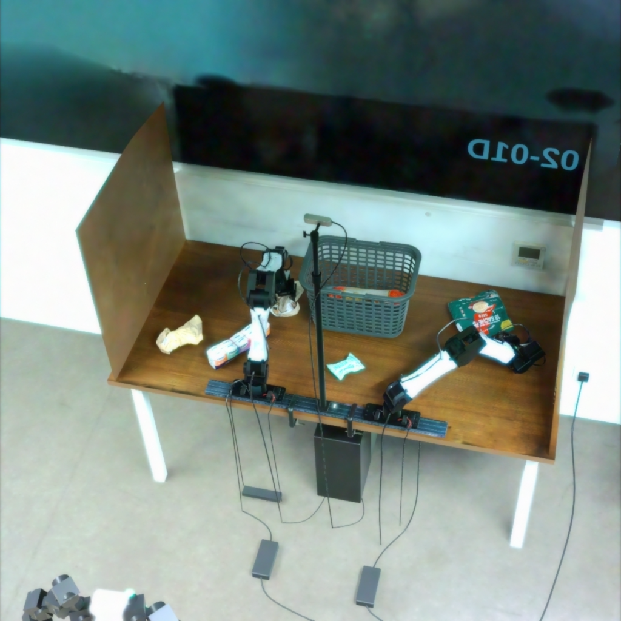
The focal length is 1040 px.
| measured depth of the dark grey plastic basket at pixel (372, 316) | 12.8 ft |
| measured depth of the beige crumpled bag at pixel (195, 332) | 13.3 ft |
| measured depth of the surface at (606, 419) | 15.1 ft |
| measured depth of the surface at (139, 258) | 13.1 ft |
| measured depth of the surface at (180, 231) | 14.4 ft |
